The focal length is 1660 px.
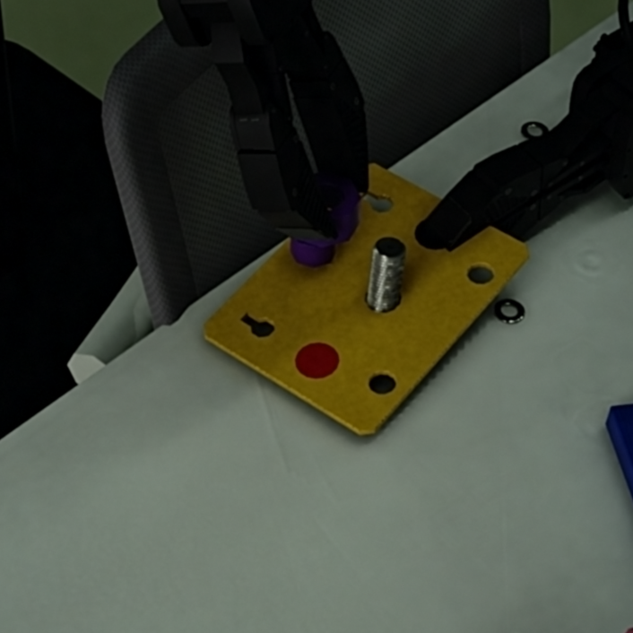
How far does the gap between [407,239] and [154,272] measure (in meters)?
0.16

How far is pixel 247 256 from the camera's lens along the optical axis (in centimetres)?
107.8

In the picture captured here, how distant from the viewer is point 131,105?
3.088ft

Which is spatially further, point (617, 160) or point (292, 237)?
point (617, 160)

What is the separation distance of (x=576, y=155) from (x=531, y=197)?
0.130ft

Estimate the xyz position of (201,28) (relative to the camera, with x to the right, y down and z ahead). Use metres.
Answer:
(-0.058, -0.145, 0.842)

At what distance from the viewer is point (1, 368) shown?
1535mm

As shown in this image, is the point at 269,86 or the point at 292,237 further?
the point at 292,237

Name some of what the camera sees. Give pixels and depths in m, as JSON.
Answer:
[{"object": "yellow plate", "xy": [437, 300], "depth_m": 1.009}, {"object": "large silver bolt", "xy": [394, 255], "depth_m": 0.975}]

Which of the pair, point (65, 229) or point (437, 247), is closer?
point (437, 247)

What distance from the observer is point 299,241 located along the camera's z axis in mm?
1012

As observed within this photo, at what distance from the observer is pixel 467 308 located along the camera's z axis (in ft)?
3.29

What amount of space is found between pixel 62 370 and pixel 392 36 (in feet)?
1.80

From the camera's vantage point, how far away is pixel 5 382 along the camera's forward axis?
1.52 meters

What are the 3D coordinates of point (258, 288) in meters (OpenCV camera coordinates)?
(-0.036, -0.017, 1.024)

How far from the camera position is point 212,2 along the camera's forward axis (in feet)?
2.68

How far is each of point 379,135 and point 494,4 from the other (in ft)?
0.45

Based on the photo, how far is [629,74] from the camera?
41.82 inches
